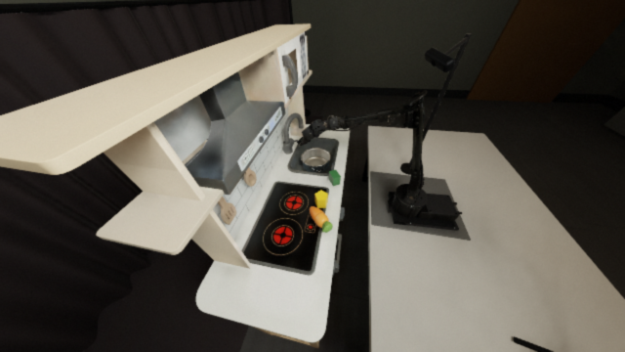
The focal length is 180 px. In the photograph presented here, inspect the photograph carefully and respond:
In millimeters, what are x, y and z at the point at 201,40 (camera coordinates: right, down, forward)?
(-726, -886, 1192)

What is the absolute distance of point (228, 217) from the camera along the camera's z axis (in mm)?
424

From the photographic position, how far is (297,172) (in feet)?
2.211

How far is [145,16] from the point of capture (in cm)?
86.6

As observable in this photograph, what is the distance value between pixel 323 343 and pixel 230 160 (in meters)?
0.872

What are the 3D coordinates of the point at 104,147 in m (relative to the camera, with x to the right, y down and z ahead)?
(-0.148, -0.021, 0.130)

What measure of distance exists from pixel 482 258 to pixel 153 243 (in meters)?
0.800

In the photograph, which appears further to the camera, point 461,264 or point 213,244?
point 461,264

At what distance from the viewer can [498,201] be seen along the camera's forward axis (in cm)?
69.7

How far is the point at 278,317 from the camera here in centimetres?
37.1

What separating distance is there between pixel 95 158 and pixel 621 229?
8.844 feet

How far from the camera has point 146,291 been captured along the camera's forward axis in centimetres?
90.6

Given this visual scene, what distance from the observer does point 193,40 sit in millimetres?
1114

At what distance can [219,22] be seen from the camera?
1.276 metres

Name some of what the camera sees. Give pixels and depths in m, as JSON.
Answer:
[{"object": "microwave door", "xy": [293, 57], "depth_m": 0.518}, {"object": "tap spout", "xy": [289, 120], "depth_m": 0.692}, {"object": "pot", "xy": [312, 159], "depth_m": 0.818}, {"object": "wooden slotted spatula", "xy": [227, 213], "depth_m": 0.414}]

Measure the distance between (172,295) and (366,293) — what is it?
944mm

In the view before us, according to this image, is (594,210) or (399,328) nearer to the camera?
(399,328)

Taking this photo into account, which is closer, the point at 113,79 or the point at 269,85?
the point at 113,79
